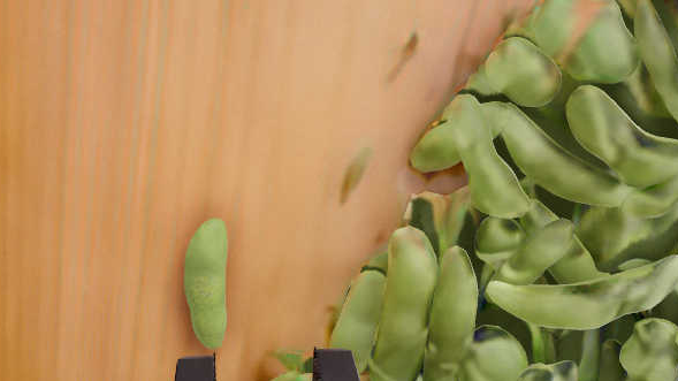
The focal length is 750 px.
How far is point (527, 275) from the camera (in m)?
0.195
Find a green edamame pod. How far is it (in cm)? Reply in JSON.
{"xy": [196, 268], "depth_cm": 20.4}
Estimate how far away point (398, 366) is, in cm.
20.7
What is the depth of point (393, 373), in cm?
20.8
